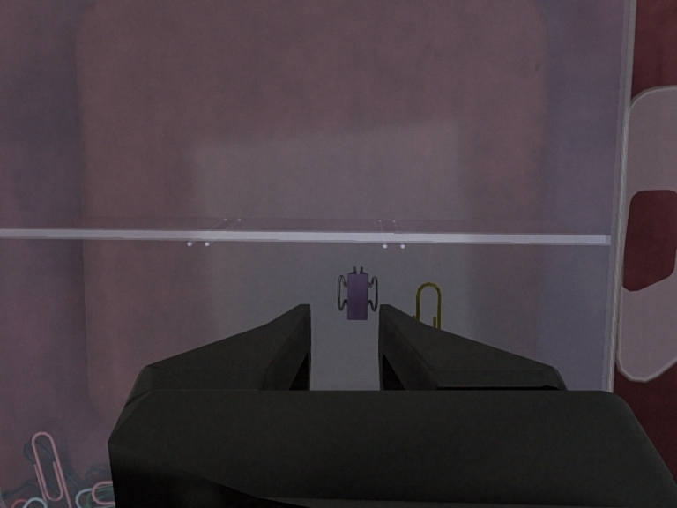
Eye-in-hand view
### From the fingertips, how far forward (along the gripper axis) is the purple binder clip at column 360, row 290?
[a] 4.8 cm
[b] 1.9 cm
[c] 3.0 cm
[b]

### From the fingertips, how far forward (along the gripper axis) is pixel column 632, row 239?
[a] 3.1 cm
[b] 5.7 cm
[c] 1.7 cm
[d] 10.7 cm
[a]

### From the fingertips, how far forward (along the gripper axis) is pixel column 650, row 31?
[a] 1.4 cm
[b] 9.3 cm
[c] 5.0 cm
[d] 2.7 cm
[c]

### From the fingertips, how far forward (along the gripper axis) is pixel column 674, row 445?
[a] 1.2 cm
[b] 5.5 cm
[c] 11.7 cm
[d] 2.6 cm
[a]

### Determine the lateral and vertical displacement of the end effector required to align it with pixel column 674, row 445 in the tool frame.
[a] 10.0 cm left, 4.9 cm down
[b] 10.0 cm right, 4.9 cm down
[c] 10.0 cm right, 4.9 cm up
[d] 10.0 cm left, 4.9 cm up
[b]

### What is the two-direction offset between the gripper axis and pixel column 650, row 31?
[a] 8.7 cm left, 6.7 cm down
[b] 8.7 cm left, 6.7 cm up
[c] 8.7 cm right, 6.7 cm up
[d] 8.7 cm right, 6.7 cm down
[c]

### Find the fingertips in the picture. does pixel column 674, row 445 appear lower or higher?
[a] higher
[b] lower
[b]

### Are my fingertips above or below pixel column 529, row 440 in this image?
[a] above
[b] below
[a]

